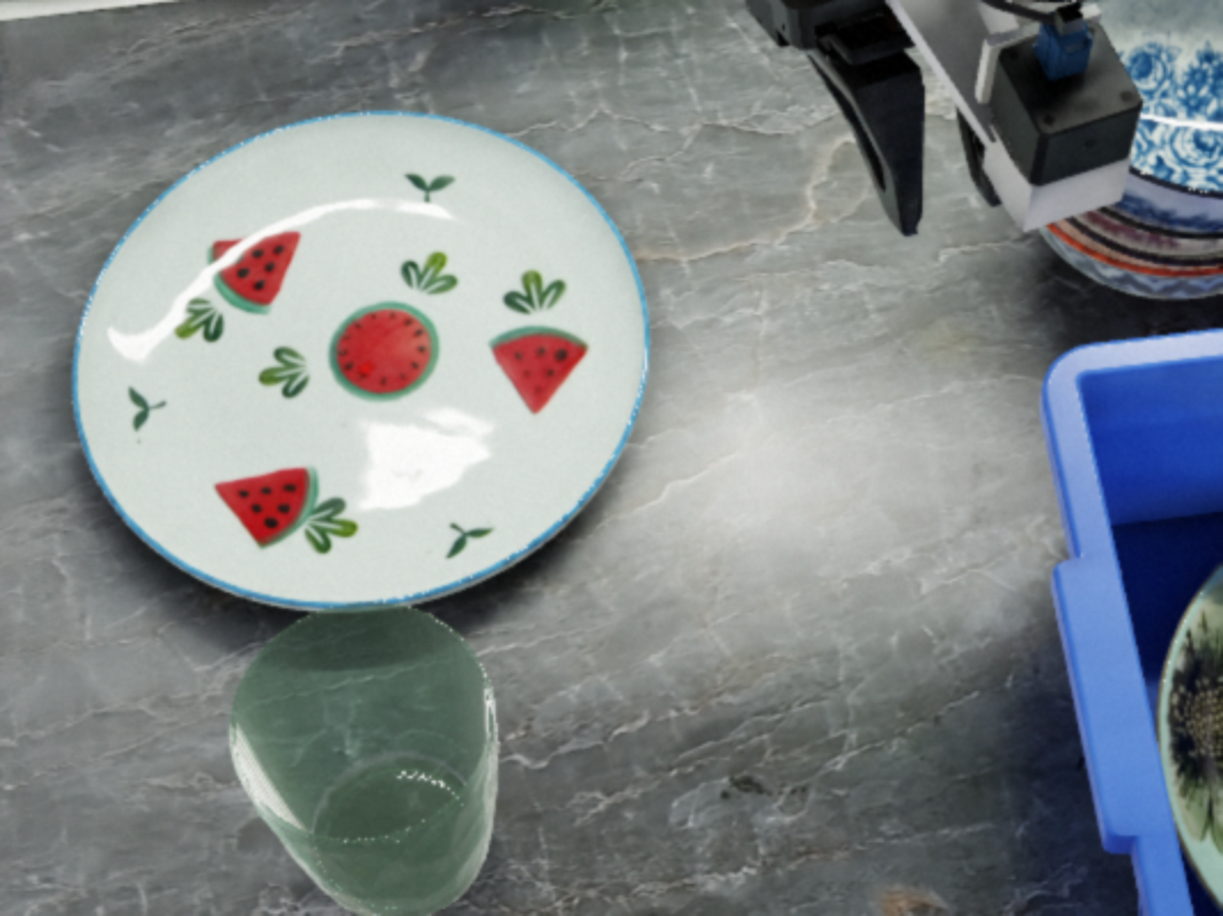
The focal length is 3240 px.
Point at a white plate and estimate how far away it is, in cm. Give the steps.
Location: (304, 460)
Edge pixels: (71, 375), (648, 344)
Span in the image = sqrt((648 - 71)^2 + (375 - 344)^2) = 578 px
Physical span: about 20.7 cm
Depth = focal length * physical span / span in the image = 3240 * 20.7 / 578 = 116.0 cm
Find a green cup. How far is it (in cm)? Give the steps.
Location: (365, 811)
Edge pixels: (231, 758), (497, 758)
Span in the image = 497 - 231 = 266 px
Physical span: about 8.2 cm
Depth = focal length * physical span / span in the image = 3240 * 8.2 / 266 = 99.9 cm
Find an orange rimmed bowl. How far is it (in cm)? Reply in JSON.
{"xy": [1068, 249], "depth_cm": 110.6}
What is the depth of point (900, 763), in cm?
107.2
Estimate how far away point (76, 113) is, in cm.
124.0
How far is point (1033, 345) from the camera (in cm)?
114.6
